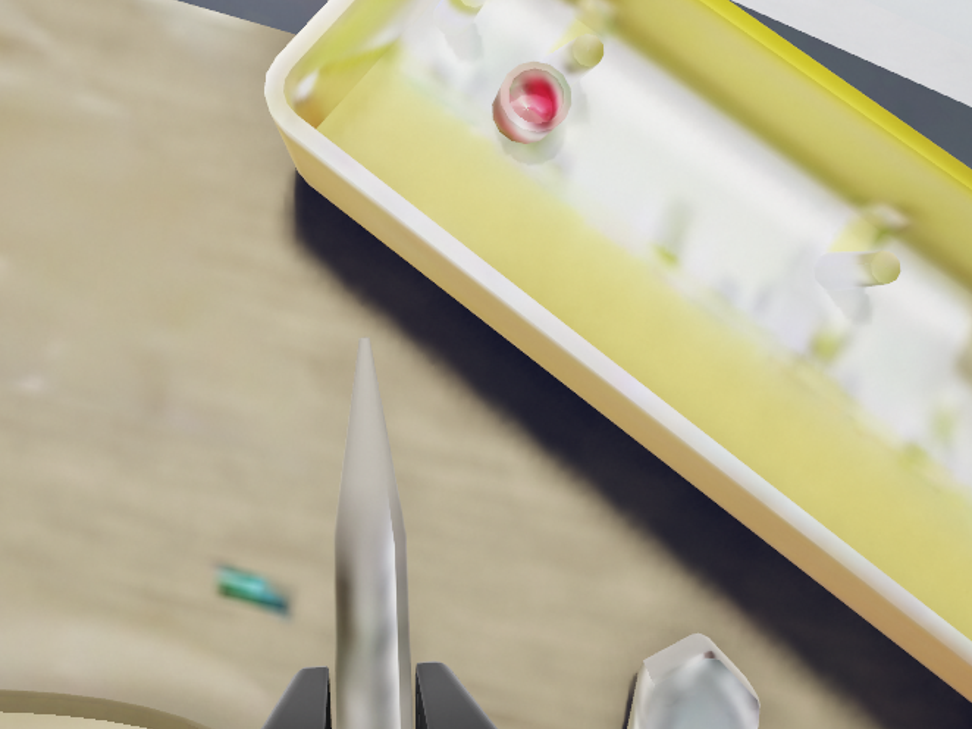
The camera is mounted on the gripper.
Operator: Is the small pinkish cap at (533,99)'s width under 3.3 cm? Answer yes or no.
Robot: Yes
